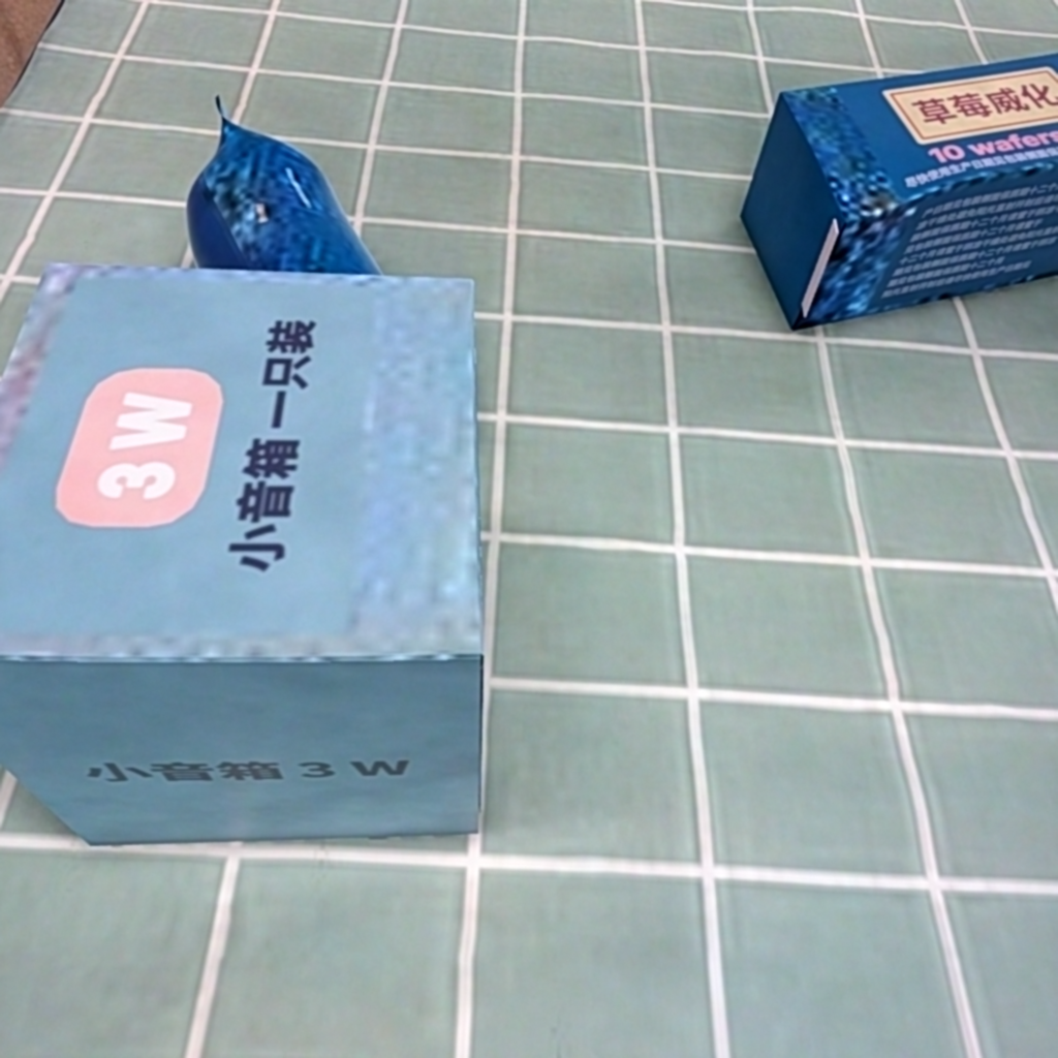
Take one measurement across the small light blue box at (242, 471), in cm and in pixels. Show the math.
Real span: about 10.3 cm
Edges: (242, 270), (242, 840)
Span in the image = 840 - 270 = 570 px
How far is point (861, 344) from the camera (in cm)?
27.3
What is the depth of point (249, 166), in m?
0.23
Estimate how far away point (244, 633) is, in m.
0.12
